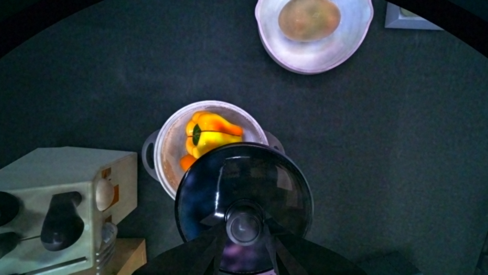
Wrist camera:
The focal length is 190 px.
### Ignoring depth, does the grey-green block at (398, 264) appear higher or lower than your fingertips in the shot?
Lower

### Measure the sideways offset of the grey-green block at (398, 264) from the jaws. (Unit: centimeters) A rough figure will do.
20 cm to the right

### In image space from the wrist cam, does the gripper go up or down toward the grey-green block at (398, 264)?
Down

